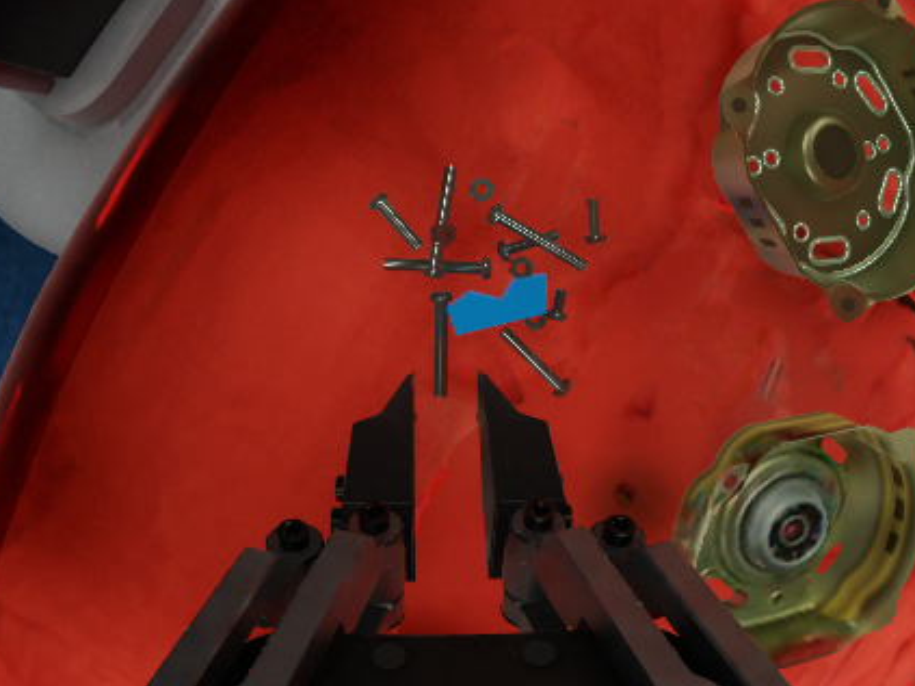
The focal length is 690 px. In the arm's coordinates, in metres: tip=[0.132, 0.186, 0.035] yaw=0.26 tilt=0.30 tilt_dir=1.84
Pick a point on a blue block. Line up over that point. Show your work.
Blue block: pixel (522, 299)
Spot straight below the gripper: (443, 366)
Error right in the picture ≈ 0.020 m
Error up in the picture ≈ 0.018 m
Picture right, in the arm's axes = (cos(yaw), sin(yaw)) = (cos(0.26), sin(0.26)) = (0.966, 0.257)
Picture up, in the arm's axes = (-sin(yaw), cos(yaw)) = (-0.257, 0.966)
Move = error right × picture right + error up × picture up = 0.020 × (0.966, 0.257) + 0.018 × (-0.257, 0.966) = (0.015, 0.023) m
New position = tip + move = (0.132, 0.186) + (0.015, 0.023) = (0.147, 0.209) m
Distance to move = √(0.015² + 0.023²) = 0.027 m
Lined up before moving (within 0.02 m)? 0.027 ≥ 0.02, so no
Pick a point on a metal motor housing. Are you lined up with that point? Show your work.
Metal motor housing: pixel (805, 122)
Spot straight below the gripper: (443, 366)
Error right in the picture ≈ 0.104 m
Error up in the picture ≈ 0.070 m
Picture right, in the arm's axes = (cos(yaw), sin(yaw)) = (cos(0.26), sin(0.26)) = (0.966, 0.257)
Picture up, in the arm's axes = (-sin(yaw), cos(yaw)) = (-0.257, 0.966)
Move = error right × picture right + error up × picture up = 0.104 × (0.966, 0.257) + 0.070 × (-0.257, 0.966) = (0.082, 0.094) m
New position = tip + move = (0.132, 0.186) + (0.082, 0.094) = (0.214, 0.280) m
Distance to move = √(0.082² + 0.094²) = 0.125 m
Lined up (within 0.02 m)? 0.125 ≥ 0.02, so no
